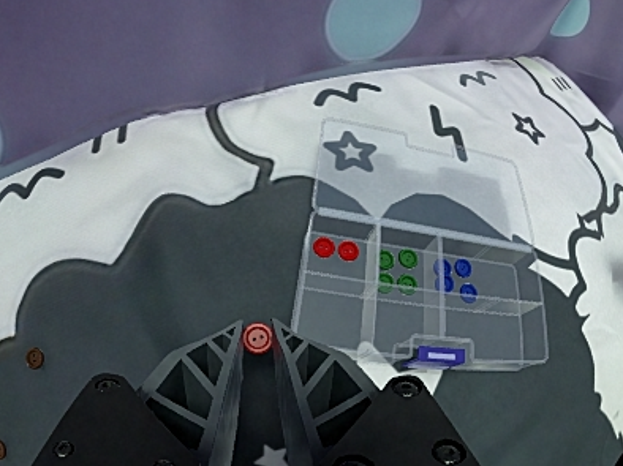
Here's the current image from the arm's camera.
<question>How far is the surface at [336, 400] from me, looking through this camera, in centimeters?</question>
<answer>8.0 cm</answer>
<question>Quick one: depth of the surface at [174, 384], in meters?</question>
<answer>0.071 m</answer>
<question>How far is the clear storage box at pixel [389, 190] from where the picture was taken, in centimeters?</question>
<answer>18.0 cm</answer>
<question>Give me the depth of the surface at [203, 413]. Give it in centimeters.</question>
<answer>7.0 cm</answer>
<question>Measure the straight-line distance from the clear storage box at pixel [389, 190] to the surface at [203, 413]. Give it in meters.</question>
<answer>0.142 m</answer>
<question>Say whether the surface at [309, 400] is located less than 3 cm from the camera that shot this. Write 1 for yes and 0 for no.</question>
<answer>0</answer>
